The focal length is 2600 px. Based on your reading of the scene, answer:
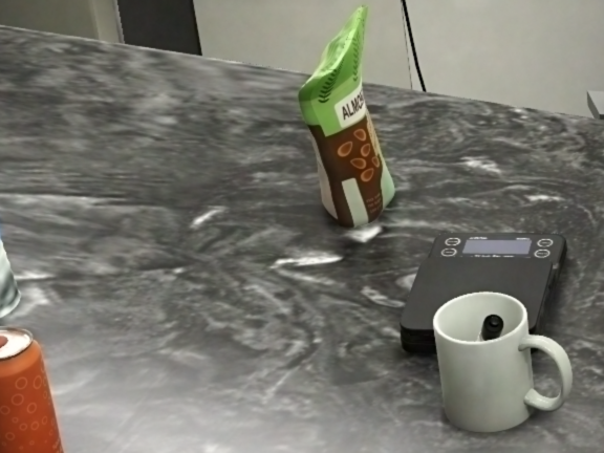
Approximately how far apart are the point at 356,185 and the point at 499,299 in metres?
0.332

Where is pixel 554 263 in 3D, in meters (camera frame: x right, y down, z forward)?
(0.238, 0.035, 2.455)

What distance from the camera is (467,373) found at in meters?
2.228

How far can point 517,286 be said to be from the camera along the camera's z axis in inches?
94.58

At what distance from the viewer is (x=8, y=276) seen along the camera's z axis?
2.530m

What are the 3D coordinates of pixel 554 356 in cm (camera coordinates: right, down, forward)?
(21.5, 11.0, 221.5)

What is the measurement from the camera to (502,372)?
7.305 feet

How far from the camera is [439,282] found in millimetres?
2426

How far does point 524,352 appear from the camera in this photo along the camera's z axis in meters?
2.237

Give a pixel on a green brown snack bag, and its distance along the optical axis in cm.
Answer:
(347,164), 254.5 cm

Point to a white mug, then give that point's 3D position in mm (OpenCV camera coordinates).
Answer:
(477, 404), at (152, 154, 2242)

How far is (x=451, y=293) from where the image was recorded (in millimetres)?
2408

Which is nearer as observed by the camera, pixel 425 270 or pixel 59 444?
pixel 59 444

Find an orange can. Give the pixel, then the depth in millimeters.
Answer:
(7, 370), 2175 millimeters

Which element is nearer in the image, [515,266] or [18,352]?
[18,352]

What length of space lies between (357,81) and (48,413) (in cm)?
51.3

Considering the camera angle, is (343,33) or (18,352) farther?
(343,33)

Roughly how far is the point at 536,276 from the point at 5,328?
0.513 metres

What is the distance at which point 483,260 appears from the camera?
2.449m

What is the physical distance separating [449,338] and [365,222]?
1.257 feet
